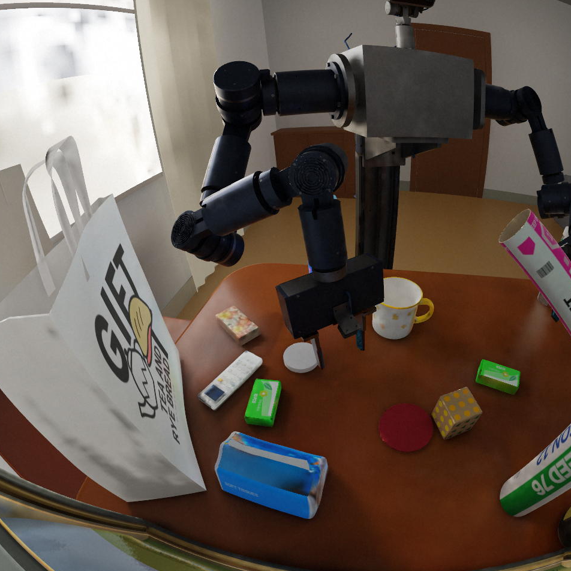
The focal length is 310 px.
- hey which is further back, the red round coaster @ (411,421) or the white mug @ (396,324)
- the white mug
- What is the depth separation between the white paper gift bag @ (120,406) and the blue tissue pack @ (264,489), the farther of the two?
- 9.3cm
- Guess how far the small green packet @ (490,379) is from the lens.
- 44.6cm
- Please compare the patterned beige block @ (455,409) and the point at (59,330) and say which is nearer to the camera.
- the point at (59,330)
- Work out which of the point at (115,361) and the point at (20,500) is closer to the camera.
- the point at (20,500)
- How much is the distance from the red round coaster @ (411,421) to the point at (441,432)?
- 5.3cm
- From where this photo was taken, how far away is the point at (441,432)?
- 40.4cm
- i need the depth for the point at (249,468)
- 33.8cm
